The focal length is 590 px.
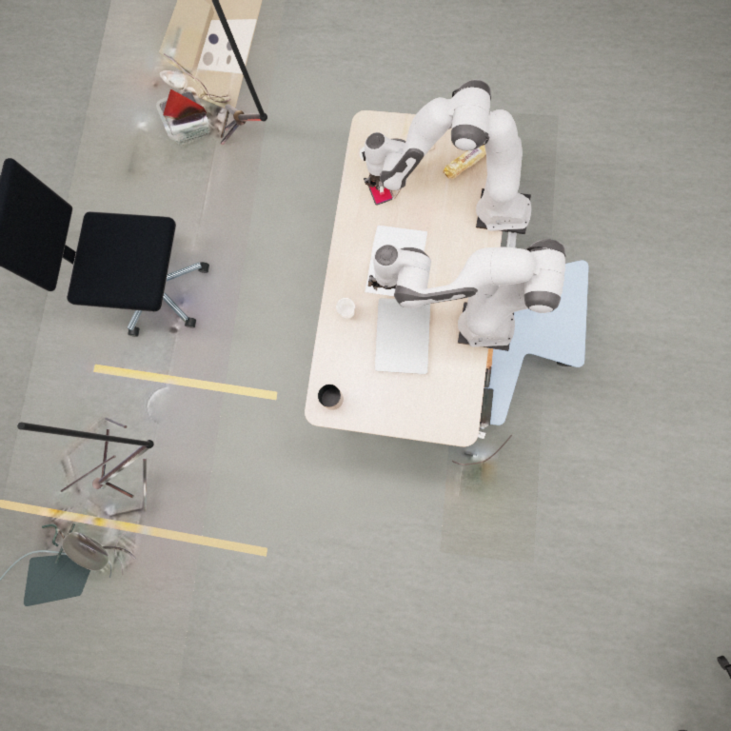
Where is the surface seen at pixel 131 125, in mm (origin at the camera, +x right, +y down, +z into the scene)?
(-1381, -1421, 3504)

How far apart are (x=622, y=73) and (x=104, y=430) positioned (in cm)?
345.3

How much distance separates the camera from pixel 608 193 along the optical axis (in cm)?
318.6

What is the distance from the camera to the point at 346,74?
11.328 feet

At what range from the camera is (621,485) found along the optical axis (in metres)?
2.894

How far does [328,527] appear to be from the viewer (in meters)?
2.968

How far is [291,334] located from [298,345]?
0.069 meters

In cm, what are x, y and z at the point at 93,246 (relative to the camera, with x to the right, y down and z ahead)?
(-129.7, -56.5, 282.8)

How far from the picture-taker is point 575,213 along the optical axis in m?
3.179

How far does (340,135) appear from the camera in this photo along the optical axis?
3381 millimetres

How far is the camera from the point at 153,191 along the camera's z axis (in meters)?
3.408

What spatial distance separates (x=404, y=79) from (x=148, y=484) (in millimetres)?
2661

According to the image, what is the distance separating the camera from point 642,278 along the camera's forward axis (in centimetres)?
308.2

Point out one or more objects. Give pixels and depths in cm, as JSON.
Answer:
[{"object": "white basket", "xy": [174, 110], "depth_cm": 332.6}, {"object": "office chair", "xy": [31, 228], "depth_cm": 251.3}, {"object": "grey laptop", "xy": [399, 339], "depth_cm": 239.1}]

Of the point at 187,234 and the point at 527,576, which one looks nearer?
the point at 527,576

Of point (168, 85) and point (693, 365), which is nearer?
point (693, 365)

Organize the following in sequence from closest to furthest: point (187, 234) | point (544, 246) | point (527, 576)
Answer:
point (544, 246)
point (527, 576)
point (187, 234)

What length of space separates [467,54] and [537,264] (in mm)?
2280
